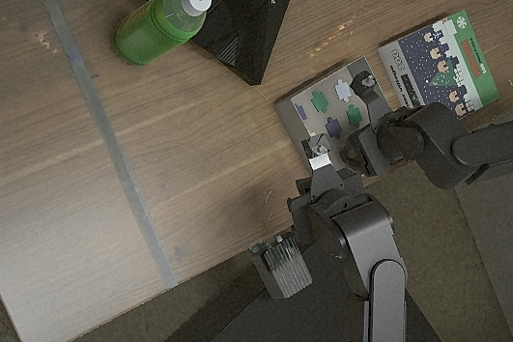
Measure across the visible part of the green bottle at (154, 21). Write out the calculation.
Actual size ≈ 6.8 cm
Edges: (143, 5), (172, 48)
Apparent size = √((172 − 143)² + (48 − 5)²) = 52 px
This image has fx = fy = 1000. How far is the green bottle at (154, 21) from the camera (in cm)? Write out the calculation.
Depth = focal length × actual size / apparent size = 1000 × 6.8 / 52 = 130.8 cm
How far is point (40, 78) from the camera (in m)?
1.30
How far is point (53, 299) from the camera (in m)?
1.28
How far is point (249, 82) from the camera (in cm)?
144.9
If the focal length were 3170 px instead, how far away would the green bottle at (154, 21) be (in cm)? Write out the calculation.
Depth = focal length × actual size / apparent size = 3170 × 6.8 / 52 = 414.5 cm
